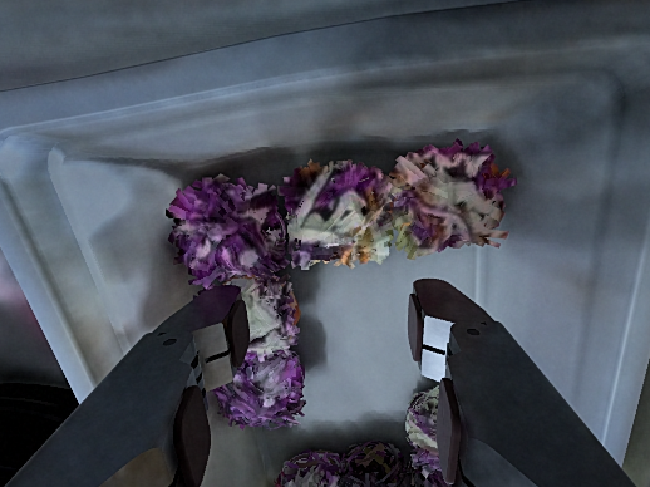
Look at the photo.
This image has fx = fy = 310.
What distance is point x=280, y=447 from the camera at (centimeters)? Answer in a sentence.

The z-distance from the camera to point x=280, y=447 is 30.4 centimeters.

Measure the straight-line distance from point x=639, y=221 to point x=293, y=301. (Unit: centimeters) Answer in a sentence.

The estimated distance from point x=293, y=301 to point x=639, y=221 is 19.2 centimeters.

Checking: how far is point x=607, y=368 from my camera right now (centimeters)? Answer in a sentence.

Looking through the camera, point x=607, y=368 is about 14.1 centimeters away.

How far does point x=639, y=221 lie from the point of view of this shot (centimeters)? Answer in a sentence.

From the look of it, point x=639, y=221 is 12.4 centimeters from the camera.

what's the real distance point x=280, y=447 to point x=507, y=54
(Unit: centimeters) Answer in a sentence.

Measured point to point, point x=280, y=447 and point x=507, y=54 are 35.7 centimeters apart.

Is point x=293, y=301 nearer the camera than point x=83, y=47 is?

Nope

How much farther than point x=507, y=54 is point x=124, y=254 from the camera (centimeters)? Answer in a sentence.

Depth-wise, point x=124, y=254 exceeds point x=507, y=54 by 6.9 centimeters.

